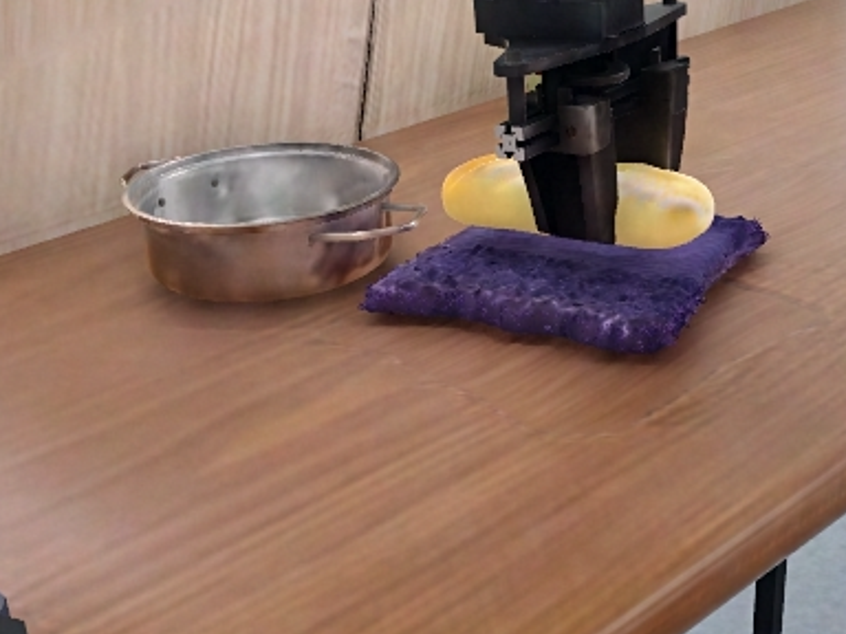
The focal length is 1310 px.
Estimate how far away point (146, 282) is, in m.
0.489
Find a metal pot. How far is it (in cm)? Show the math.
Location: (212, 232)
Edge pixels: (143, 242), (389, 201)
Size in the image = √((389 − 143)² + (242 − 201)²) = 249 px
True size ≈ 9.0 cm
Depth = focal length × true size / size in the image = 1310 × 9.0 / 249 = 47.3 cm
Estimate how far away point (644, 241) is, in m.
0.415
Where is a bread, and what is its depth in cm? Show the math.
Location: (655, 210)
Edge pixels: (617, 205), (713, 205)
Size in the image = 713 − 617 = 96 px
True size ≈ 3.0 cm
Depth = focal length × true size / size in the image = 1310 × 3.0 / 96 = 40.9 cm
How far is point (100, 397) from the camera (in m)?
0.403
